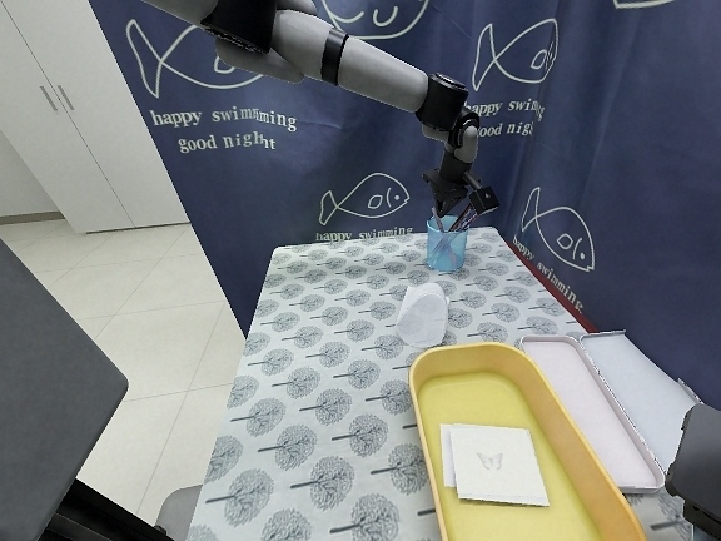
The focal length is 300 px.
| the white translucent bag at (413, 327) depth from viewpoint | 507 mm |
| the blue pen cup at (443, 257) depth from viewpoint | 612 mm |
| the yellow container at (496, 386) minus the point at (495, 535) depth | 124 mm |
| the white card at (483, 471) depth estimate | 311 mm |
| camera range to the point at (373, 474) | 337 mm |
| the point at (188, 332) or the point at (456, 452) in front | the point at (456, 452) |
